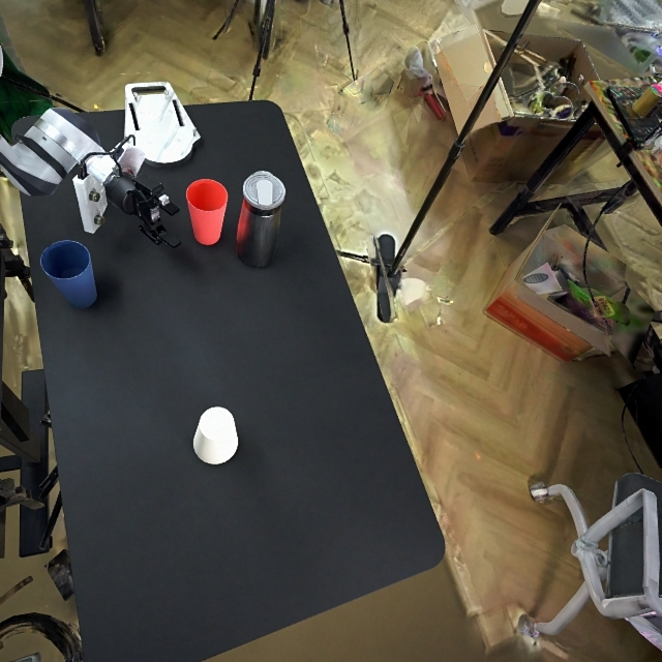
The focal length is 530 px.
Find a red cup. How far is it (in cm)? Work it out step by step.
Position in the image: (211, 208)
Edge pixels: (206, 179), (206, 245)
Size in the image = 245 - 179 = 66 px
Physical size ≈ 15.9 cm
Depth = focal length × physical size / size in the image = 530 × 15.9 / 66 = 127.7 cm
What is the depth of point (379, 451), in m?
1.135
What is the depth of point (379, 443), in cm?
114.3
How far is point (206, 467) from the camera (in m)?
1.048
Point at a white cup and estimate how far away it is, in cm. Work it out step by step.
Position in the image: (217, 422)
Edge pixels: (194, 435), (236, 435)
Size in the image = 236 - 194 = 42 px
Physical size ≈ 7.9 cm
Depth = focal length × physical size / size in the image = 530 × 7.9 / 42 = 99.7 cm
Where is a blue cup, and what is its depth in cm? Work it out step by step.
Position in the image: (67, 265)
Edge pixels: (52, 243), (96, 299)
Size in the image = √((96 - 52)² + (299 - 243)²) = 71 px
Physical size ≈ 15.1 cm
Depth = focal length × physical size / size in the image = 530 × 15.1 / 71 = 112.7 cm
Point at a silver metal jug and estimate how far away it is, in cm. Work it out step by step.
Position in the image: (250, 237)
Edge pixels: (237, 230), (278, 237)
Size in the image = √((278 - 237)² + (237 - 230)²) = 42 px
Physical size ≈ 9.1 cm
Depth = focal length × physical size / size in the image = 530 × 9.1 / 42 = 114.8 cm
